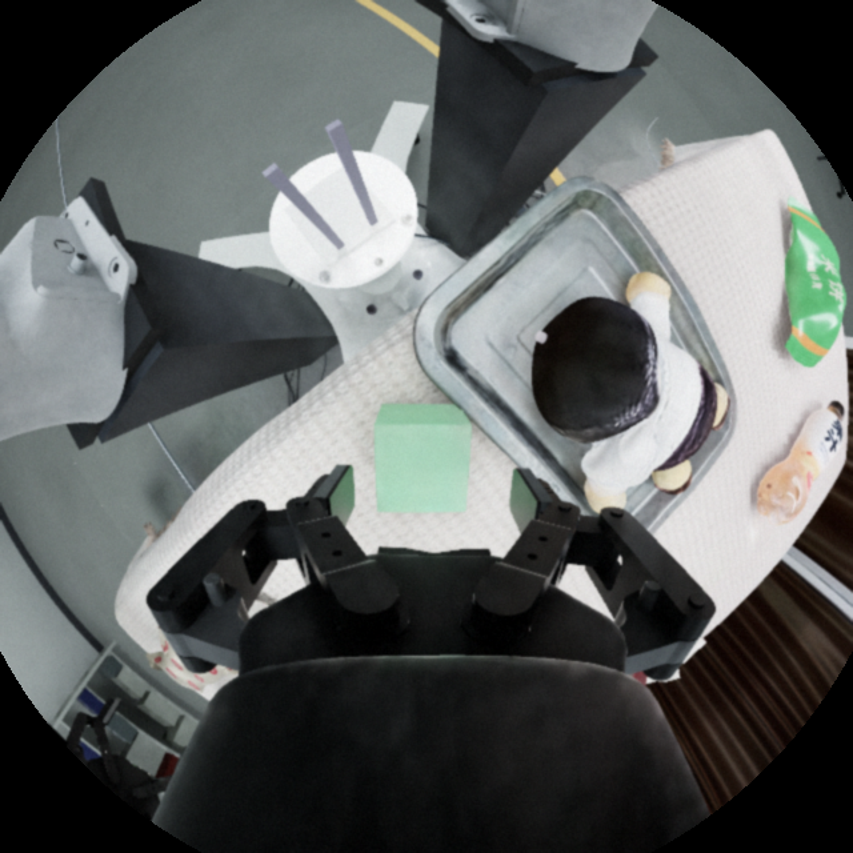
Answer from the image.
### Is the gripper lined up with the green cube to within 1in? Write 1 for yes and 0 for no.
1

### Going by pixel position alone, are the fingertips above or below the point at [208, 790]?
Above

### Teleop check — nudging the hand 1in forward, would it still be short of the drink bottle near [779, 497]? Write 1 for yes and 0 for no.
1

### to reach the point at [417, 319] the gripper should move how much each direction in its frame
Left: 0.3in / up: 3.1in / forward: 1.9in

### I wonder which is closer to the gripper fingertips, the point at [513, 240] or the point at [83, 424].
The point at [513, 240]

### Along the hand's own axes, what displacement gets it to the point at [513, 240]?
Right: 1.9in / up: 5.0in / forward: 1.9in

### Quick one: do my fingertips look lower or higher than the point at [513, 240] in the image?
Lower

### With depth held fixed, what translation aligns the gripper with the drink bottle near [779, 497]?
Right: 14.4in / down: 2.3in

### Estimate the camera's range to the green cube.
6.7in

